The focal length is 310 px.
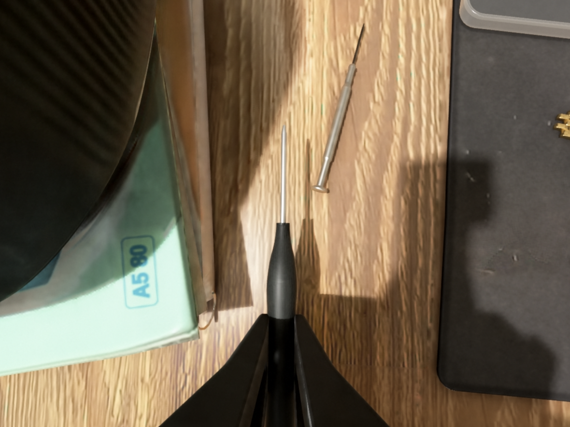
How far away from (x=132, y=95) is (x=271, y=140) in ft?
0.228

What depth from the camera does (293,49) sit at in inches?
5.42

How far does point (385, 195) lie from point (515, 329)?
0.070 m

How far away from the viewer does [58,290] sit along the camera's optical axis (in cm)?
9.7

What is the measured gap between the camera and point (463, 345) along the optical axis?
0.117 m

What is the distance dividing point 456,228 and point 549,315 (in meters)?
0.046

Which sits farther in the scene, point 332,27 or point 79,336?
point 332,27

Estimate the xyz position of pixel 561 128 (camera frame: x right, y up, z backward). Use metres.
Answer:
(0.106, 0.033, -0.117)

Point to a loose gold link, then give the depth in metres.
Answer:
(566, 132), 0.117 metres

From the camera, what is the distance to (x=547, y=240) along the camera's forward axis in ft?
0.383

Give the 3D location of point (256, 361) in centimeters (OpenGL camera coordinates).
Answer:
(-0.7, -3.5, -7.3)

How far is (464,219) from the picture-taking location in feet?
0.396

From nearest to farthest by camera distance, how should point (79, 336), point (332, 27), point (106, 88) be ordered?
point (106, 88)
point (79, 336)
point (332, 27)

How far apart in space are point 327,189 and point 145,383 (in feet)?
0.371

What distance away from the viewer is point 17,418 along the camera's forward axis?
0.137 meters

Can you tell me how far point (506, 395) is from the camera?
11.4 centimetres

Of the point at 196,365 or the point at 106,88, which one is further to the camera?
the point at 196,365

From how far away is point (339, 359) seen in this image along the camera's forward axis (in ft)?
0.408

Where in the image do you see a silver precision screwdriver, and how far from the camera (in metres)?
(342, 99), 0.129 metres
